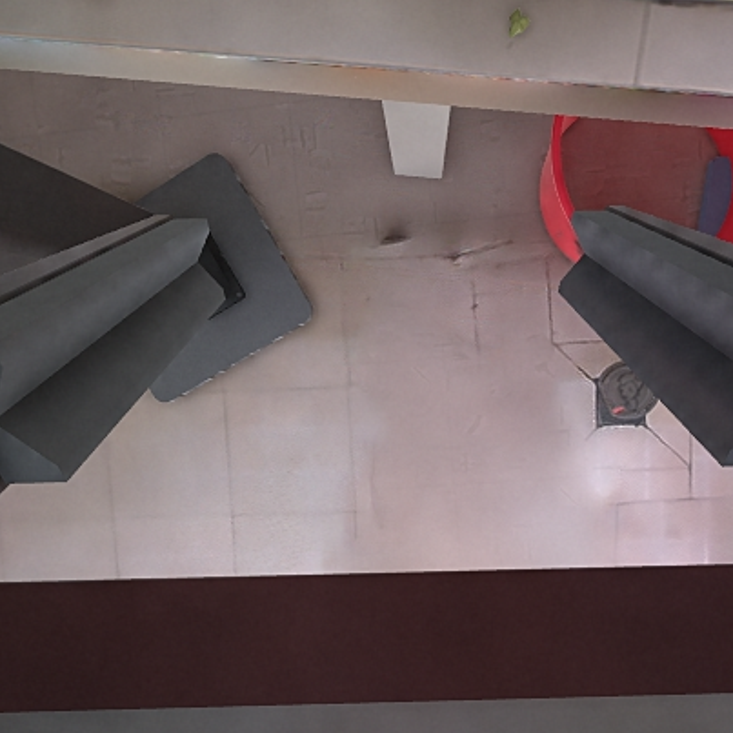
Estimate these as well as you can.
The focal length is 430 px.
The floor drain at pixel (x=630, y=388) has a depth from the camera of 35.7in.
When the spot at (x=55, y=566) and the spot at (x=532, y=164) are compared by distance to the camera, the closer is the spot at (x=532, y=164).
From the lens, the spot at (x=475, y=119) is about 36.1in away.
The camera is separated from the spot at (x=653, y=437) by 35.7in.
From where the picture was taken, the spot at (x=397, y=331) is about 38.2in away.
